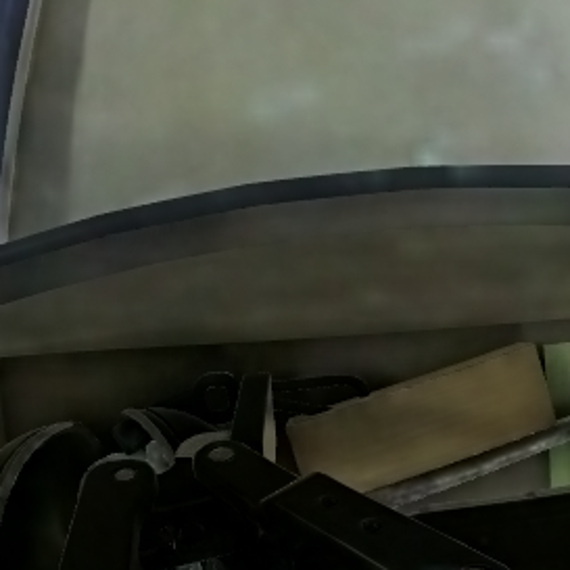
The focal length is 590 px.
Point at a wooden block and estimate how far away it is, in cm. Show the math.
Position in the image: (366, 431)
Opposite edges: (296, 465), (546, 382)
Apparent size = √((546 − 296)² + (465 − 382)²) = 263 px
Real size ≈ 7.6 cm
Distance = focal length × real size ÷ apparent size = 590 × 7.6 ÷ 263 = 17.0 cm
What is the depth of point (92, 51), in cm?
18.2
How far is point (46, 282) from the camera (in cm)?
7.8
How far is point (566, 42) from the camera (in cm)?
18.1
